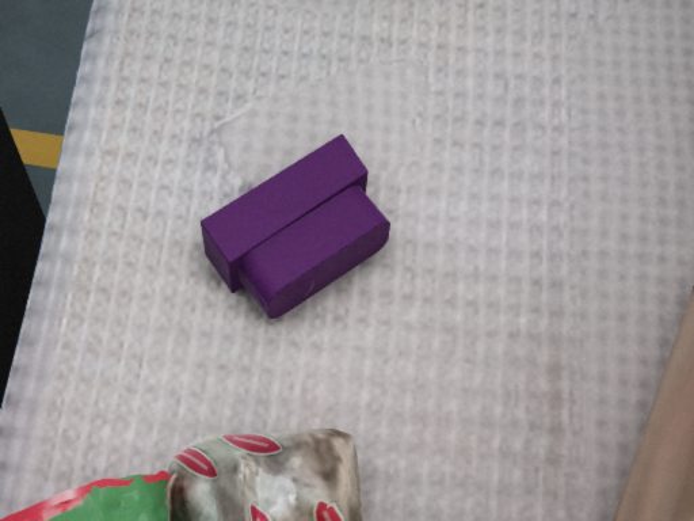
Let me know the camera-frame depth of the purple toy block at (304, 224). 17 inches.
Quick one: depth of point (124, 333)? 17 inches.
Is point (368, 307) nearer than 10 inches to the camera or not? No.
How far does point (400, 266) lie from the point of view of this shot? 17 inches.
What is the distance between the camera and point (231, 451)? 14 inches.
